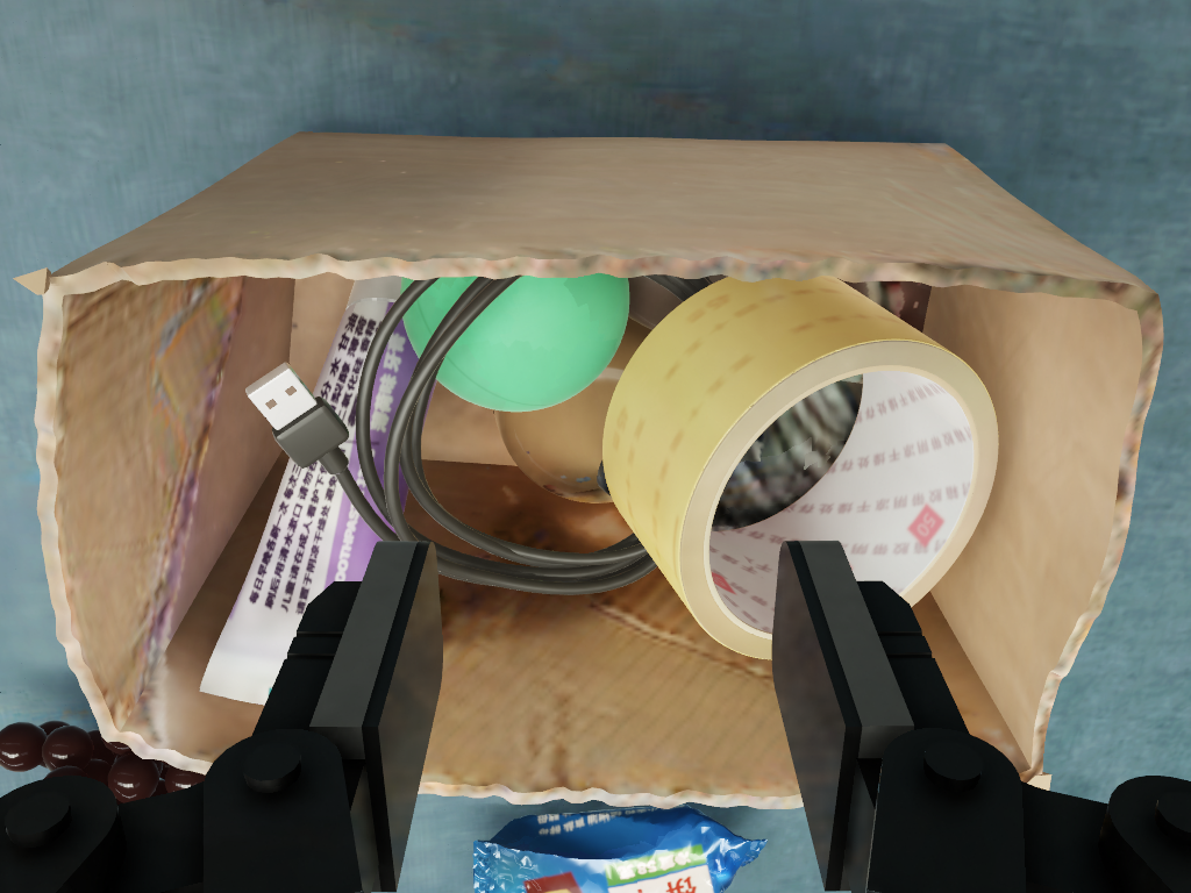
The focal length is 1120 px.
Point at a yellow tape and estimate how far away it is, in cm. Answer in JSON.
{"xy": [665, 441], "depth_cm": 27.2}
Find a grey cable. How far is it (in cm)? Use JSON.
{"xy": [593, 572], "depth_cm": 33.2}
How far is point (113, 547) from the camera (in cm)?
27.8
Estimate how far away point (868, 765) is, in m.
0.108
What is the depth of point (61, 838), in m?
0.093
